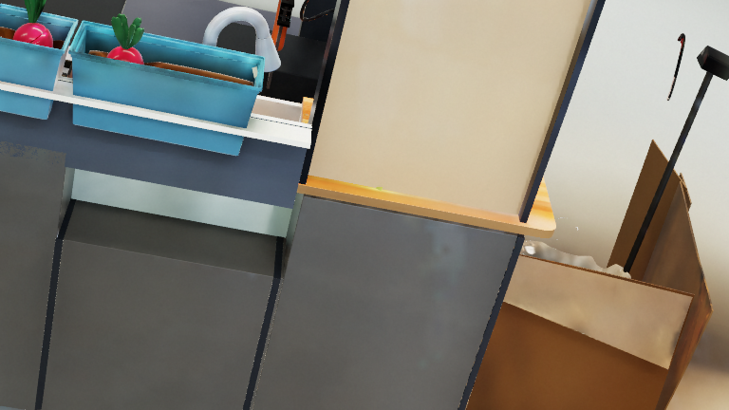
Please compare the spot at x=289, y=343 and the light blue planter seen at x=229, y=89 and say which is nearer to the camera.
the light blue planter seen at x=229, y=89
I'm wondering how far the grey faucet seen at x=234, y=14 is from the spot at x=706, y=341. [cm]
150 cm
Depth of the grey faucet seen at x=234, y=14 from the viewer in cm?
184 cm
